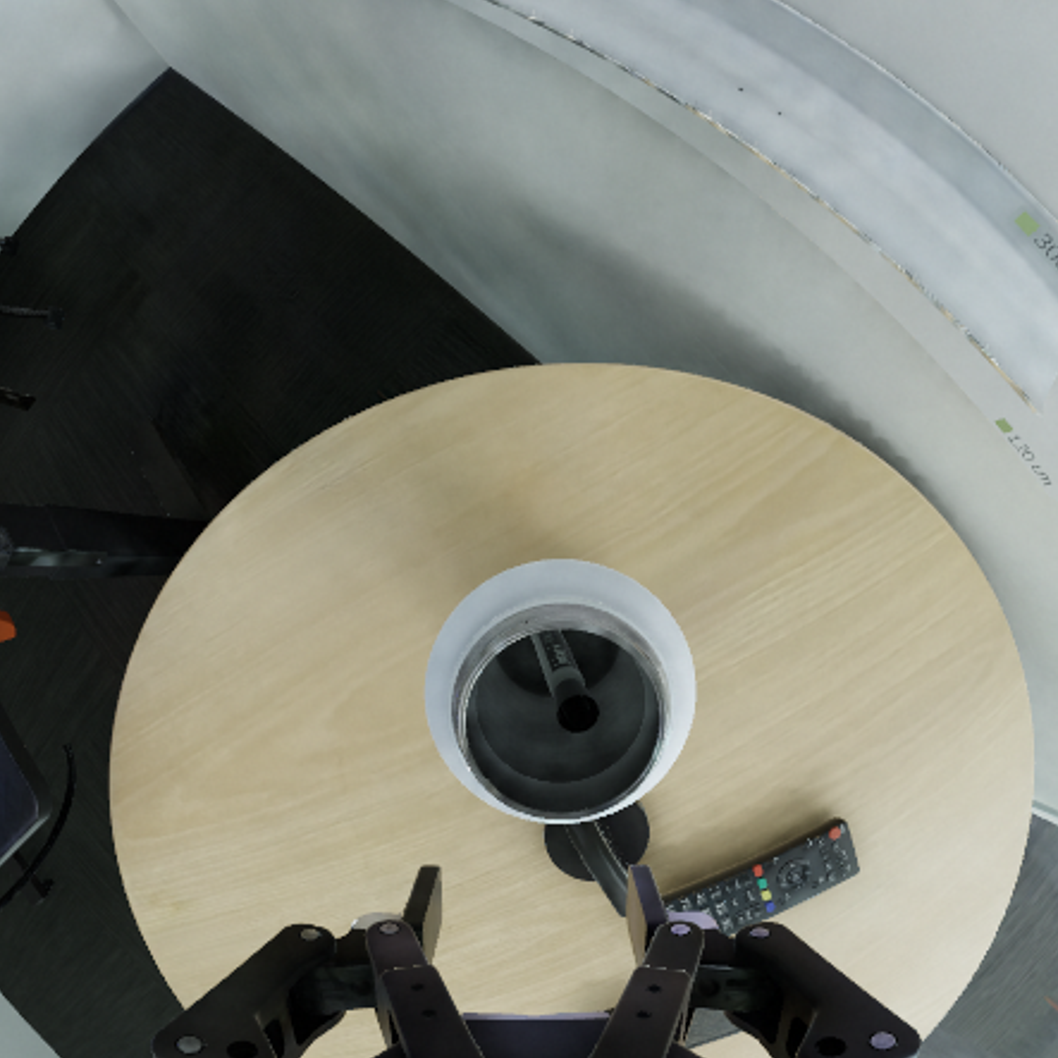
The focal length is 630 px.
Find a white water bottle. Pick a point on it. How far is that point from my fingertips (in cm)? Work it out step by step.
Where the fingertips would meet: pixel (534, 889), depth ≈ 16.9 cm
White water bottle: pixel (643, 665), depth ≈ 16.2 cm
Ahead = object depth - fingertip depth = 16.2 - 16.9 = -0.7 cm
Right of the fingertips ≈ 2.9 cm
Down from the fingertips ≈ -7.7 cm
Straight-line distance = sqrt(ahead^2 + right^2 + down^2) = sqrt((-0.7)^2 + 2.9^2 + (-7.7)^2) = 8.3 cm
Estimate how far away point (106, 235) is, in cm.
116.3
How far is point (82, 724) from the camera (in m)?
1.050
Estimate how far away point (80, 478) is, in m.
1.103
